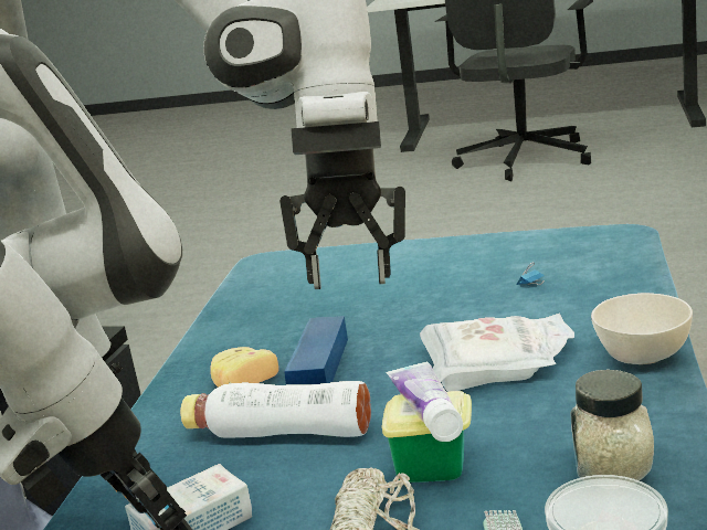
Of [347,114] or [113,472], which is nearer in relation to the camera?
[113,472]

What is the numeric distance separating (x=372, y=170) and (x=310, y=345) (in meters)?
0.317

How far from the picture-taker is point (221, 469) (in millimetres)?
1072

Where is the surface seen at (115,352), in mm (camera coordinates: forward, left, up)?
(1493, 348, -128)

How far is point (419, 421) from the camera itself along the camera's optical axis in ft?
3.394

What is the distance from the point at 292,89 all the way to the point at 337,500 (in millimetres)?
470

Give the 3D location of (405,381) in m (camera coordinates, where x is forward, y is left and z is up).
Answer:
(1.079, -0.055, -0.123)

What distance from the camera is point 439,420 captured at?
98.1 centimetres

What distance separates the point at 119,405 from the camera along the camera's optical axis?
3.051 feet

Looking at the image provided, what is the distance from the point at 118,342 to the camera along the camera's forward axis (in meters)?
1.507

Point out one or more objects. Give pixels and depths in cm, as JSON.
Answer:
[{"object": "white snack bag", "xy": [465, 347], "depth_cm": 124.6}, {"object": "white bottle", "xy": [245, 417], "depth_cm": 116.8}, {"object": "dark blue box", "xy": [326, 337], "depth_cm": 134.7}, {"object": "beige bowl", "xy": [639, 321], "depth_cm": 128.8}, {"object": "jar", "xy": [605, 456], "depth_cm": 97.7}, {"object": "beige braided rope", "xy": [367, 491], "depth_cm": 100.1}]

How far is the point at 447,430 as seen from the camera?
0.984m

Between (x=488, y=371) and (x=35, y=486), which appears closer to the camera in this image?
(x=35, y=486)

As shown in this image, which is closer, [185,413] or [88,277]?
[88,277]

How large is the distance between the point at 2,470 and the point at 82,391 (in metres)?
0.093

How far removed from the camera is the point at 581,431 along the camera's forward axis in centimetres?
99.3

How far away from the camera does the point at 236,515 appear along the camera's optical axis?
3.395ft

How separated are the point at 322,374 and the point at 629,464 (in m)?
0.421
